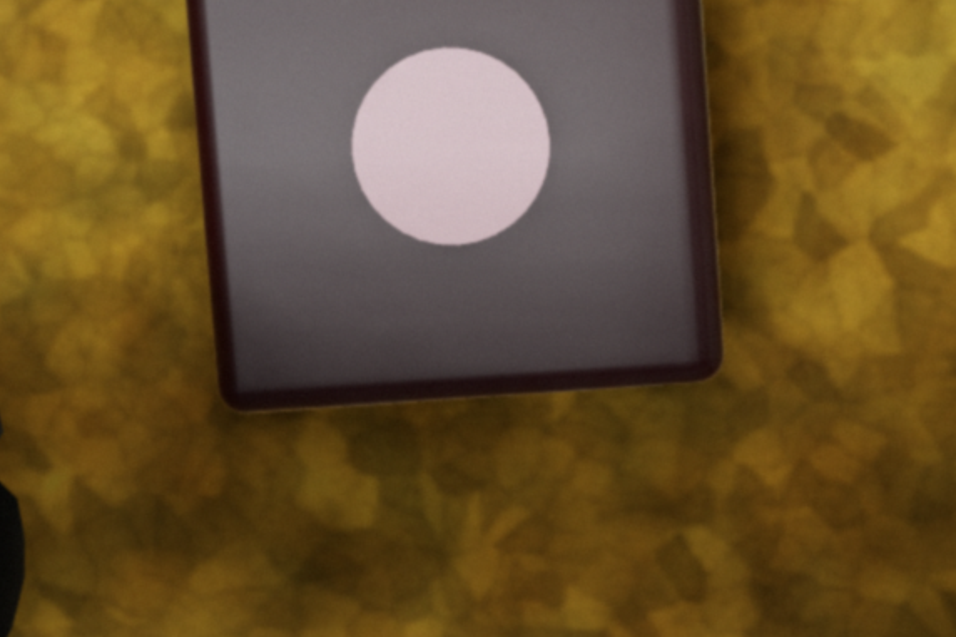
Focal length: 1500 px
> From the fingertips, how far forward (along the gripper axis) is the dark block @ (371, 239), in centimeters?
Around 2.2 centimeters forward.
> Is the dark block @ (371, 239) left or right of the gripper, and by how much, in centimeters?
That's 2.3 centimeters left.
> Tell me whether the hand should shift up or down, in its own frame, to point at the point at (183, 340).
It's down in the gripper's frame.
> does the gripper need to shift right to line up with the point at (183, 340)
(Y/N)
N
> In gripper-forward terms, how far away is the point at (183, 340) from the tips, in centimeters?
5.1 centimeters more.
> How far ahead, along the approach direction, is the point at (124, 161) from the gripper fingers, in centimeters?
The point at (124, 161): 5.6 centimeters.
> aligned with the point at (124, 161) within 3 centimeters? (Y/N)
N
